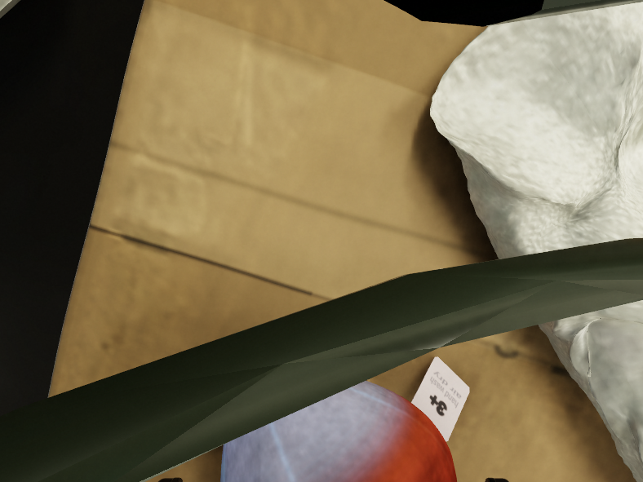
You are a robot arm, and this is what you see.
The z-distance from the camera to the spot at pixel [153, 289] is 178 millimeters.
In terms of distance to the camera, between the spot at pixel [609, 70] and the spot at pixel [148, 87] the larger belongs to the spot at pixel [148, 87].
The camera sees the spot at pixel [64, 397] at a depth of 18 millimeters.
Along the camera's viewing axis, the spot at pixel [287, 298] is 178 millimeters out.
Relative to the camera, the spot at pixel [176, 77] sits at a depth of 165 millimeters.
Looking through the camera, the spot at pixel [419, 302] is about 24 millimeters away.
